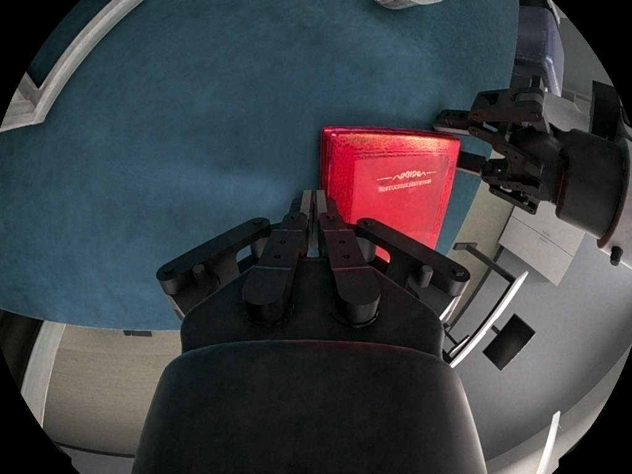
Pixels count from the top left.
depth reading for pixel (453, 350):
137.7cm.
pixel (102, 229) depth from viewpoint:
10.5cm.
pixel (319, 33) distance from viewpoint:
10.5cm.
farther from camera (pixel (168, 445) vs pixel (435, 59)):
Pixel (435, 59).
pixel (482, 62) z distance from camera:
16.3cm.
